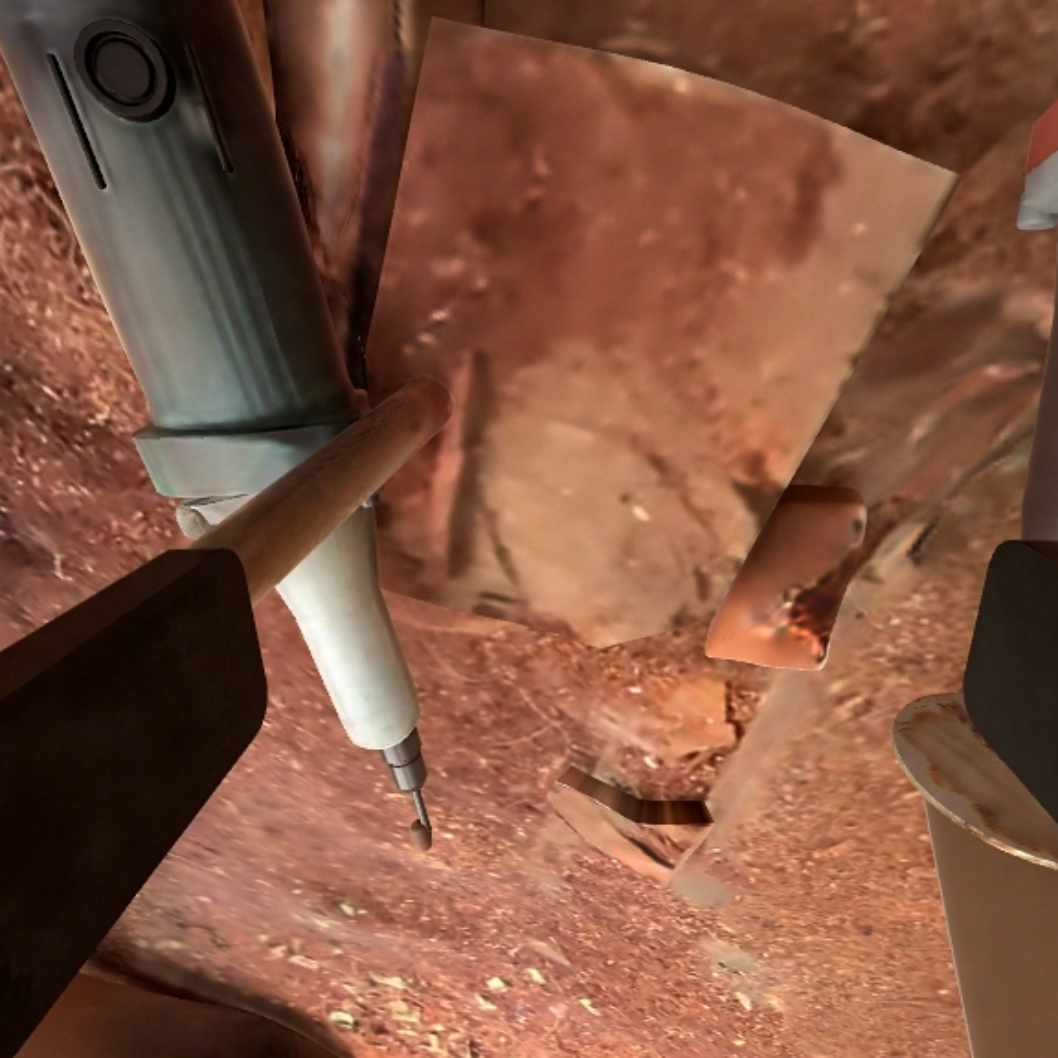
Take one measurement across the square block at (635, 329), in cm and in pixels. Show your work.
Real size ~ 20.0 cm
Opposite edges: (555, 633), (703, 75)
Size in the image = sqrt((703 - 555)**2 + (633 - 75)**2) = 577 px
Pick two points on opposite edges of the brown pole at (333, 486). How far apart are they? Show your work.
Real size ~ 1.8 cm
Opposite edges: (307, 459), (356, 510)
Size in the image = sqrt((356 - 307)**2 + (510 - 459)**2) = 71 px
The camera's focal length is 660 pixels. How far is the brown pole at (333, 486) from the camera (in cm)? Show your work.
Depth = focal length * real size / size in the image = 660 * 1.8 / 71 = 16.7 cm
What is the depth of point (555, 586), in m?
0.270
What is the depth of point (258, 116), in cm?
18.9
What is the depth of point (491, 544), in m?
0.262
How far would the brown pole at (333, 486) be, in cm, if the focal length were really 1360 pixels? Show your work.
Depth = focal length * real size / size in the image = 1360 * 1.8 / 71 = 34.5 cm
